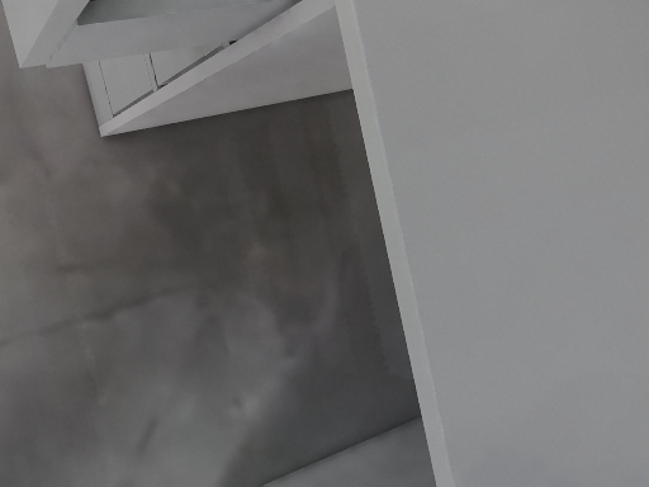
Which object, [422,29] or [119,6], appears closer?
[422,29]

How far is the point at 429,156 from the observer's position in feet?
1.00

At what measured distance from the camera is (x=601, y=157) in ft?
1.14

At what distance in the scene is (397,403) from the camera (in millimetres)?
1169

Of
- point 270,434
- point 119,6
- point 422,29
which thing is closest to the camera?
point 422,29

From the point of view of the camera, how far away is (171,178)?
1.01 metres

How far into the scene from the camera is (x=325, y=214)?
110.9 cm

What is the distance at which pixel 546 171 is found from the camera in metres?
0.33

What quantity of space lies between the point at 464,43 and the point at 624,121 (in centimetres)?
9.4

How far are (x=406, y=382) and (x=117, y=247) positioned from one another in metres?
0.48

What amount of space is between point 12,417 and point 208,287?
0.28 meters

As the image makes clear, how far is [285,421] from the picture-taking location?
1.08m

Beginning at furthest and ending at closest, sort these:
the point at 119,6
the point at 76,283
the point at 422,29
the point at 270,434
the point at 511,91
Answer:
1. the point at 270,434
2. the point at 76,283
3. the point at 119,6
4. the point at 511,91
5. the point at 422,29

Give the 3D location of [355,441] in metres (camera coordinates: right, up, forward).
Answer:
(0.045, -0.290, 1.136)

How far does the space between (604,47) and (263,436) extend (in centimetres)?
83.1

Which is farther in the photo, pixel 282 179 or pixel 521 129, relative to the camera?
pixel 282 179

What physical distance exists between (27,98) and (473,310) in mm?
763

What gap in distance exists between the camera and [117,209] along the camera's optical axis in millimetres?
975

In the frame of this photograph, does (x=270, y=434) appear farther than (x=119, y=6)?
Yes

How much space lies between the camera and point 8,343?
918 millimetres

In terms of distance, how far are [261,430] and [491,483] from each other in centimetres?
78.0

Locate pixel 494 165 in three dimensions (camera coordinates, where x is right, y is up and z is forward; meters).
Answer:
(0.070, 0.032, 0.319)

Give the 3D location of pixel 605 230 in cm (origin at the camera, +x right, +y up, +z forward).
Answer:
(12.6, 0.6, 34.9)
